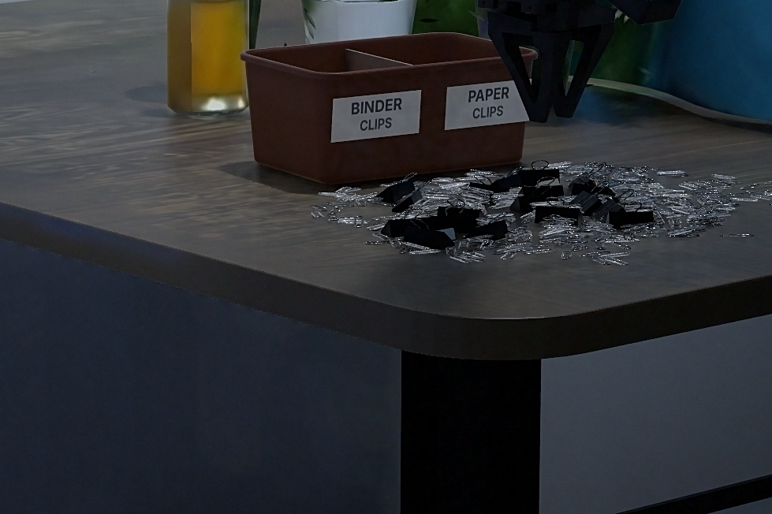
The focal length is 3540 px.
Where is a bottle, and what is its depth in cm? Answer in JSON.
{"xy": [210, 54], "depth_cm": 297.9}
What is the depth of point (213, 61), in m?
2.980
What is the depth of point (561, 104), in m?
2.673
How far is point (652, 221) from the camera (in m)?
2.533
